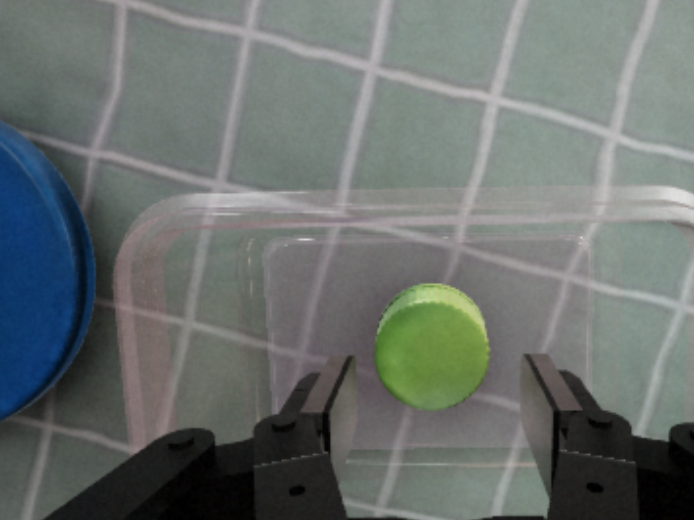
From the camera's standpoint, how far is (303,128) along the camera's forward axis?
0.17 meters

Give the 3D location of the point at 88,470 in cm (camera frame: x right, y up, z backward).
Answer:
(-8.6, -7.1, -20.4)

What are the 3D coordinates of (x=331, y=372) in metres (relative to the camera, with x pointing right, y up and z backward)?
(-0.003, -0.029, -0.141)

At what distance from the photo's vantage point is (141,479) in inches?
3.92

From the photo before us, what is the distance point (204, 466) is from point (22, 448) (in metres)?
0.13

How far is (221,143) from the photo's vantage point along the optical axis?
0.571ft

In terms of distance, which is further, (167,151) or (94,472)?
(94,472)

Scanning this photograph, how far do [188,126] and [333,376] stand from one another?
0.09 m

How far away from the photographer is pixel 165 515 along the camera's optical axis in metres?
0.11

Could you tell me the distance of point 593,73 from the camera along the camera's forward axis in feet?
0.49

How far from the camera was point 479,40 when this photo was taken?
154 millimetres

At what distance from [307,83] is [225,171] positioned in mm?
39

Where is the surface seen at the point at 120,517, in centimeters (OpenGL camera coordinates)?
(-3.3, -3.9, -9.0)

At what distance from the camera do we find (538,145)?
0.16 meters

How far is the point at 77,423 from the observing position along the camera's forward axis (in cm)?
20.2

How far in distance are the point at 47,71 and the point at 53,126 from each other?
0.055 ft

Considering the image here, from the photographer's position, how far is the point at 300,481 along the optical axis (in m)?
0.09

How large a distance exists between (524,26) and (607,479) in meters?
0.13

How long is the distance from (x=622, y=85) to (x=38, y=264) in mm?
187
